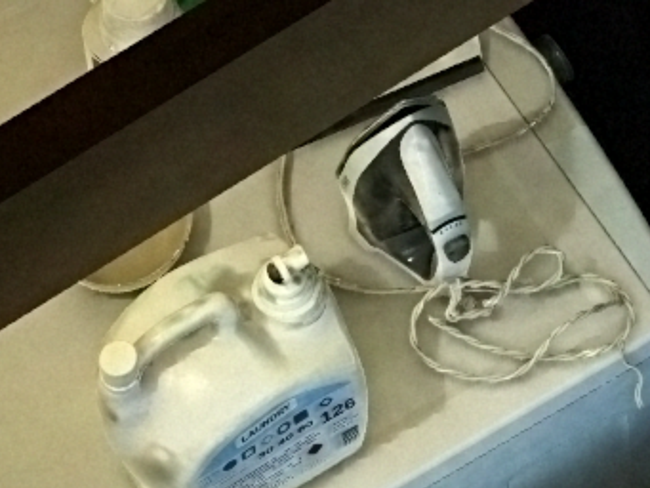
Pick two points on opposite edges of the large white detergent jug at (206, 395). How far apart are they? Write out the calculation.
True size ≈ 23.1 cm
Edge pixels: (114, 451), (340, 315)
Size in the image = √((340 − 114)² + (451 − 315)²) = 264 px
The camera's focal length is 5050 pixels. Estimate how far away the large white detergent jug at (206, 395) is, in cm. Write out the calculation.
Distance = focal length × true size ÷ size in the image = 5050 × 23.1 ÷ 264 = 441.9 cm
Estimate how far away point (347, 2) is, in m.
3.065
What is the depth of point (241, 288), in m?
4.424
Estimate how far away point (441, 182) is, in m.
4.471
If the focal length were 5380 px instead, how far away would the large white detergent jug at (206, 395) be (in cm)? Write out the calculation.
Distance = focal length × true size ÷ size in the image = 5380 × 23.1 ÷ 264 = 470.8 cm
